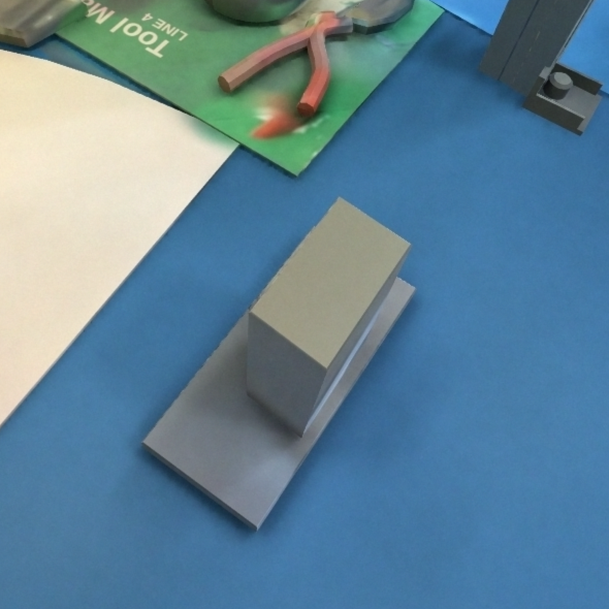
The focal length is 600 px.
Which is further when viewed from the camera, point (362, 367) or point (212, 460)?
point (362, 367)

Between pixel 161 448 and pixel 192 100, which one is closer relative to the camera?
pixel 161 448

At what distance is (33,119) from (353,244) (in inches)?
9.55

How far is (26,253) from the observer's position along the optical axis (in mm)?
310

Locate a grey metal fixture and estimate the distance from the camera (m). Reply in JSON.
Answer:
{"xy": [234, 444], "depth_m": 0.266}

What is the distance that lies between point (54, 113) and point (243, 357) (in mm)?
197

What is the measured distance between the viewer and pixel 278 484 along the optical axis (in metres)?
0.261

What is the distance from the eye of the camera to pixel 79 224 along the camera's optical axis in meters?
0.321

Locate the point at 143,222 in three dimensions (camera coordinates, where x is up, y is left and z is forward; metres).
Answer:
(0.045, 0.088, 0.326)

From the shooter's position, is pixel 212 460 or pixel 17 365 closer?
pixel 212 460

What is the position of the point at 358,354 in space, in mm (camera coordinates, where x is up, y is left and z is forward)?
(-24, -26, 291)

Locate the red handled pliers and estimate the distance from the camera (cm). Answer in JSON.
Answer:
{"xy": [389, 7], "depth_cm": 40.3}

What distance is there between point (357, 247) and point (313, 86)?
0.189 meters

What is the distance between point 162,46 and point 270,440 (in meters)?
0.265

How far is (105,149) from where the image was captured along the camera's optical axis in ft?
1.131

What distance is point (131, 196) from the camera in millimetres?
332

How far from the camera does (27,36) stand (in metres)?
0.367

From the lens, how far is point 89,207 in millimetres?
326

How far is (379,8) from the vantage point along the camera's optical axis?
0.402 m
